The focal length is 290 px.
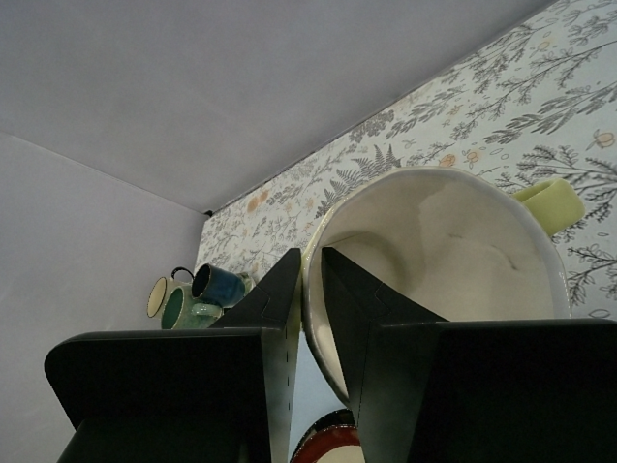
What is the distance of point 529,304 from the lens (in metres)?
0.10

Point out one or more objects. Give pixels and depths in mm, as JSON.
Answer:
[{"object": "dark blue mug", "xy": [227, 289], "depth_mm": 509}]

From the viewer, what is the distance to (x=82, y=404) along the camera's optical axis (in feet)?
0.13

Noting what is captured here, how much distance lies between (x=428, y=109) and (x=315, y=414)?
1.355ft

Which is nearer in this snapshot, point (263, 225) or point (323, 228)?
point (323, 228)

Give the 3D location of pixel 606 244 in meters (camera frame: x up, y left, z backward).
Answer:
(-0.010, -0.225, -0.233)

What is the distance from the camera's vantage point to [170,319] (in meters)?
0.57

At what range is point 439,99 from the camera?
392mm

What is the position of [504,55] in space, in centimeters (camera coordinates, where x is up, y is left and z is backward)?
(20.3, -22.4, -34.9)

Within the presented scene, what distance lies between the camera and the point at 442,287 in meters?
0.16

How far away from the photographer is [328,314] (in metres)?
0.10

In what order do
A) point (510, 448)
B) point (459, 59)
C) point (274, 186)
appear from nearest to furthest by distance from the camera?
point (510, 448)
point (459, 59)
point (274, 186)

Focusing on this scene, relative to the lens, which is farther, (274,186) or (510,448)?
(274,186)

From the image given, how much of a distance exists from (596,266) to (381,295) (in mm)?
257

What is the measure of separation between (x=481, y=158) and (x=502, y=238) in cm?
25.6

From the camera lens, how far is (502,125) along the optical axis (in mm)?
321

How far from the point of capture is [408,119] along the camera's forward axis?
417 millimetres

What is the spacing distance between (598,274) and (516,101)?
0.629 feet
